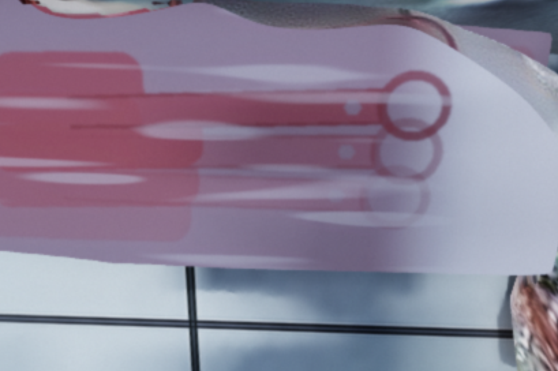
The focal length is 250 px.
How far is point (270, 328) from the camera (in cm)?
17.0
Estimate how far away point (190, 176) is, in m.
0.121
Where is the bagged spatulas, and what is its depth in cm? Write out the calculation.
Position in the image: (268, 138)
Opposite edges: (255, 268), (262, 1)
Size in the image = sqrt((262 - 255)**2 + (268 - 1)**2) = 267 px
Real size ~ 12.6 cm
Distance from the camera = focal length * real size / size in the image = 250 * 12.6 / 267 = 11.8 cm
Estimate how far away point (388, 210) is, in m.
0.122
